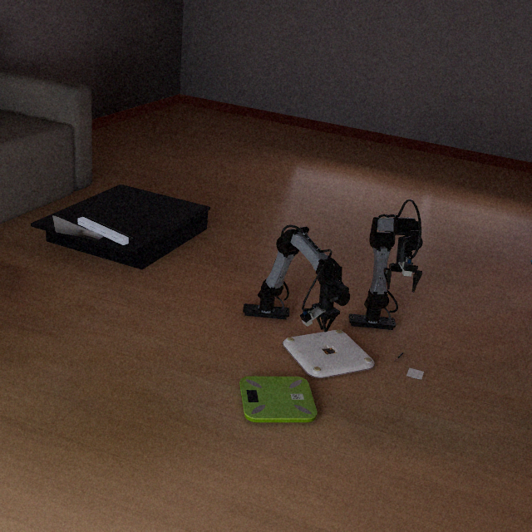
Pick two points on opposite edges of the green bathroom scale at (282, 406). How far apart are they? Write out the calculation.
Real size ≈ 25.3 cm
Edge pixels: (242, 399), (313, 399)
Apparent size = 313 − 242 = 71 px
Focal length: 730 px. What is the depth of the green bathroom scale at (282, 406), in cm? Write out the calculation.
Depth = focal length × real size ÷ apparent size = 730 × 25.3 ÷ 71 = 260.1 cm
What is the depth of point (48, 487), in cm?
211.6
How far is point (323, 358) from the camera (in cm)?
285.2
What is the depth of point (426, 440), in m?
2.48
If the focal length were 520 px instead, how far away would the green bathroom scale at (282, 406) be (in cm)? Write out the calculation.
Depth = focal length × real size ÷ apparent size = 520 × 25.3 ÷ 71 = 185.3 cm
